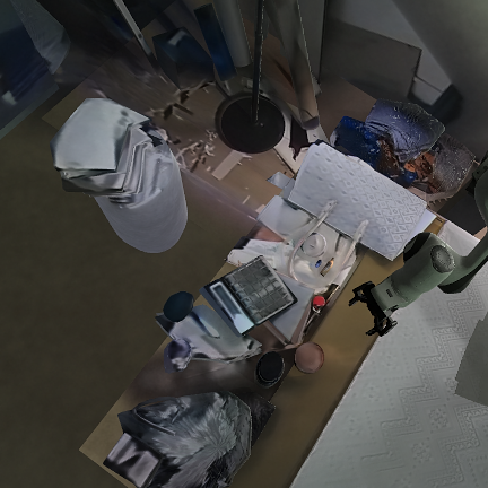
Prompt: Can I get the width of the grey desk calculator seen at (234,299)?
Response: 0.20 m

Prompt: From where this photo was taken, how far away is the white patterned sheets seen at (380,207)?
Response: 1.52 m

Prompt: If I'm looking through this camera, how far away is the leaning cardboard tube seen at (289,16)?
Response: 2.07 m

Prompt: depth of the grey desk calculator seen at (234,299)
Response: 1.25 m

